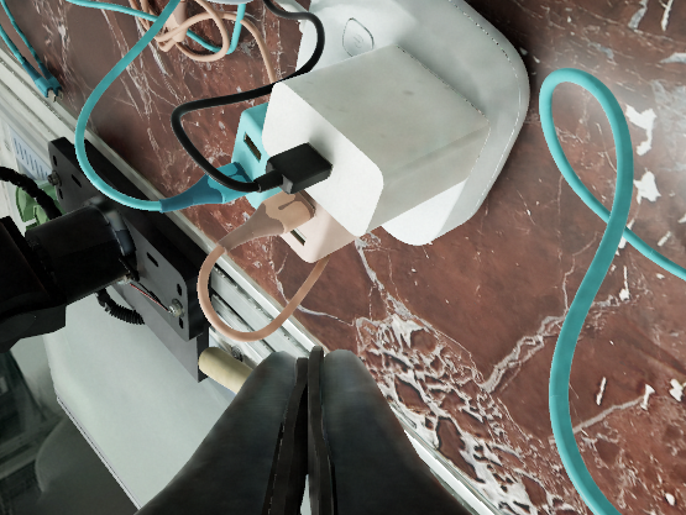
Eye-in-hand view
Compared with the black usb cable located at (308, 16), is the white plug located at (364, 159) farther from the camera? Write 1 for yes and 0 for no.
0
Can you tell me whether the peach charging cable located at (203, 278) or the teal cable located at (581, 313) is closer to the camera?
The teal cable.
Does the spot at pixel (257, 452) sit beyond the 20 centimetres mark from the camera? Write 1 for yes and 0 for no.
0
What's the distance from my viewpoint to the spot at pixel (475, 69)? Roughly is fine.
28 centimetres.
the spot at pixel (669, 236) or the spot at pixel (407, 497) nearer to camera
The spot at pixel (407, 497).
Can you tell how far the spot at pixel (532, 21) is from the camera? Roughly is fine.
29 centimetres.
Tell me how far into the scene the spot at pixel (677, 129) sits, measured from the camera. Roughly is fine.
26 centimetres.
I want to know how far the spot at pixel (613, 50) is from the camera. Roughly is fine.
27 centimetres.
